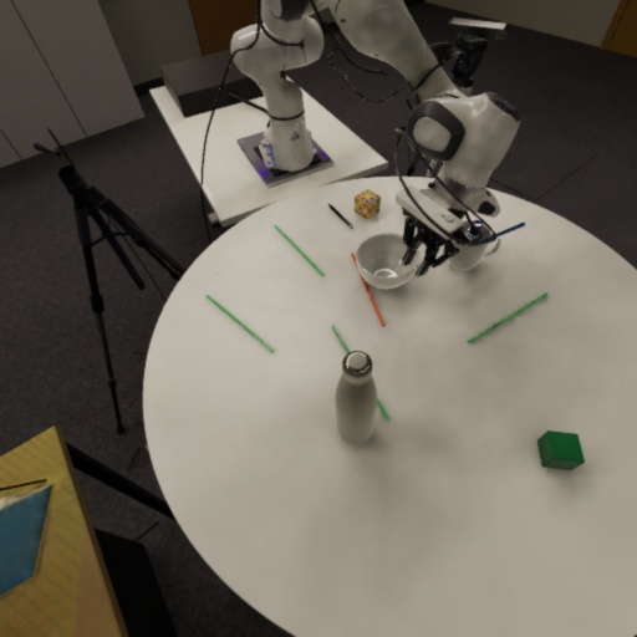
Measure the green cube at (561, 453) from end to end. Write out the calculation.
True span ≈ 6.3 cm
Edge pixels: (561, 432), (561, 469)
Span in pixels = 469 - 432 = 37 px
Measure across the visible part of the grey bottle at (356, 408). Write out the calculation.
True span ≈ 6.6 cm
Edge pixels: (335, 408), (376, 408)
Span in pixels = 376 - 335 = 41 px
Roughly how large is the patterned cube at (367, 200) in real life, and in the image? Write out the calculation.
True span ≈ 8.6 cm
Edge pixels: (367, 189), (367, 218)
Span in pixels = 218 - 189 = 29 px
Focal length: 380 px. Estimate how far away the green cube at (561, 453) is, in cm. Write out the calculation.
Distance = focal length · true span / span in pixels = 380 · 6.3 / 37 = 64.7 cm
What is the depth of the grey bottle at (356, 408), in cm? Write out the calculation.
Distance = focal length · true span / span in pixels = 380 · 6.6 / 41 = 61.2 cm
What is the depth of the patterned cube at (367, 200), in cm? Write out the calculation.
Distance = focal length · true span / span in pixels = 380 · 8.6 / 29 = 112.7 cm
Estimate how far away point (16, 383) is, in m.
1.71
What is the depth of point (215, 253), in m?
1.07
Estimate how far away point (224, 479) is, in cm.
69.6
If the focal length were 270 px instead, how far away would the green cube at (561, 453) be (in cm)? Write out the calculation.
Distance = focal length · true span / span in pixels = 270 · 6.3 / 37 = 46.0 cm
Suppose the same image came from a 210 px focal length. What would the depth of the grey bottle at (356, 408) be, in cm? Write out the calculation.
Distance = focal length · true span / span in pixels = 210 · 6.6 / 41 = 33.8 cm
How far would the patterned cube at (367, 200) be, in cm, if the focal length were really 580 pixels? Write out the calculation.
Distance = focal length · true span / span in pixels = 580 · 8.6 / 29 = 172.0 cm
